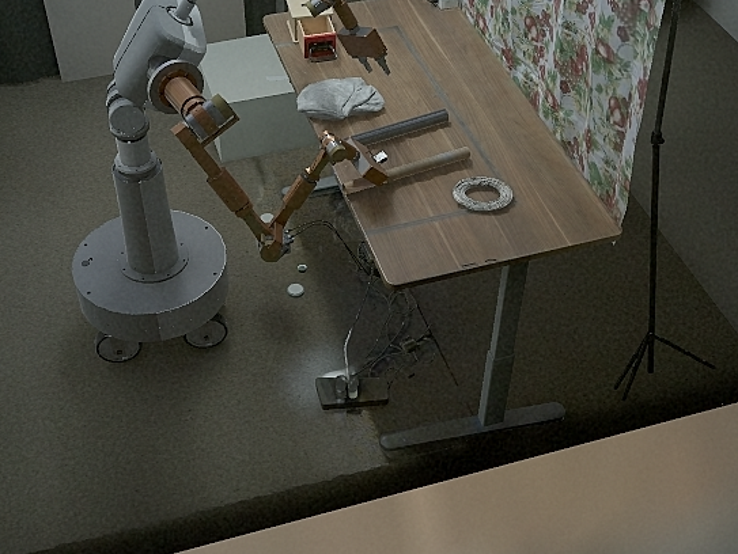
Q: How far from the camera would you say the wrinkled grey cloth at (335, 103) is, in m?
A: 3.41 m
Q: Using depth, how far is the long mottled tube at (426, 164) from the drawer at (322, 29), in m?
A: 0.84 m
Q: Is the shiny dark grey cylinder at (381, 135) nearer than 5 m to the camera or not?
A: yes
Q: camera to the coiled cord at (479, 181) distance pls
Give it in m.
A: 3.20 m
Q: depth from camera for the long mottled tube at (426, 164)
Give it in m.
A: 3.22 m
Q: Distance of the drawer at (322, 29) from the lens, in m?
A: 3.76 m
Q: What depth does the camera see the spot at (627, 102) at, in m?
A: 2.92 m
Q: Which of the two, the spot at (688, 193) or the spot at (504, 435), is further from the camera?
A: the spot at (688, 193)
